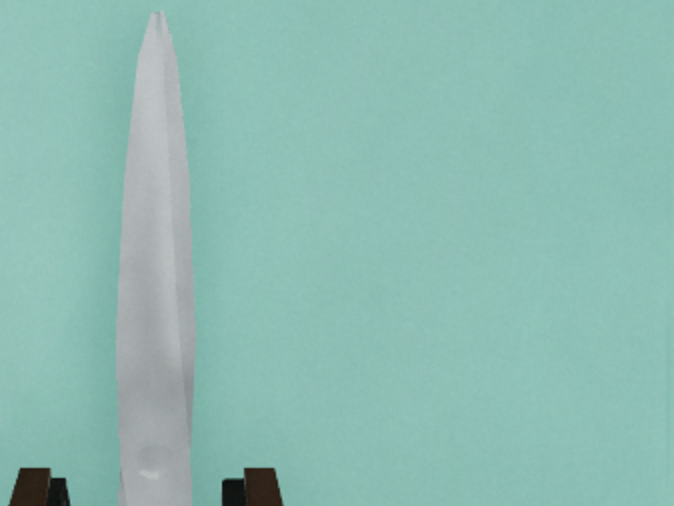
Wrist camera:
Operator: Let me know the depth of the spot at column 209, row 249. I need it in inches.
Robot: around 5.8 inches
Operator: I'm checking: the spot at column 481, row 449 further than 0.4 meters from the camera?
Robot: no
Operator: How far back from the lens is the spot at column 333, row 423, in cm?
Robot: around 15.9 centimeters
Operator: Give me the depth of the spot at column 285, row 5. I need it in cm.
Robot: around 13.8 centimeters
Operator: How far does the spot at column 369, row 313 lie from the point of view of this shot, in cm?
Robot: around 15.4 centimeters
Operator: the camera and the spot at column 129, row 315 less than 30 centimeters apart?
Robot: yes
